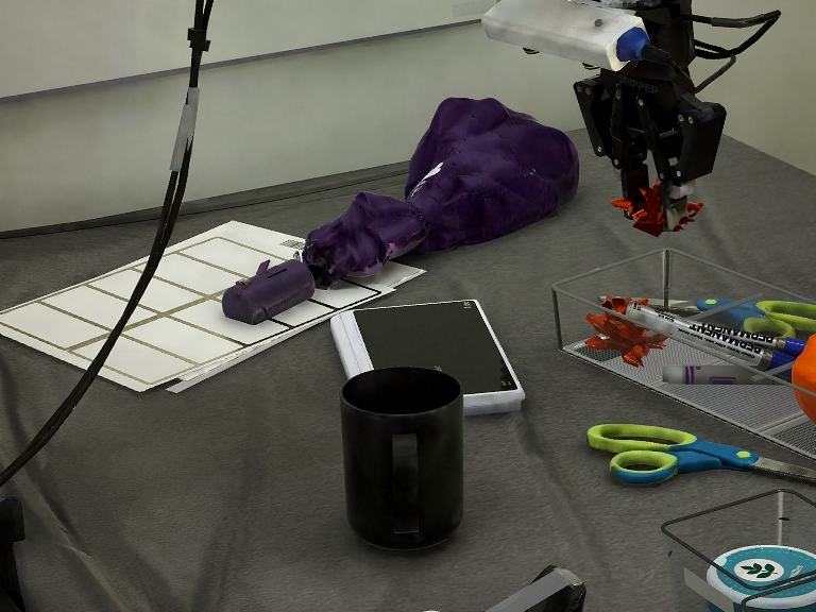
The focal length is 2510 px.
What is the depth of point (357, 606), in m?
1.605
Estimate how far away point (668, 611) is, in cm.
158.5
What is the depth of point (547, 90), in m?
2.478
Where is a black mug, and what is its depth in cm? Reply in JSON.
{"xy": [423, 464], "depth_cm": 163.7}
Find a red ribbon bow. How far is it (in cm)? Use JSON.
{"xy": [647, 210], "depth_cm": 187.1}
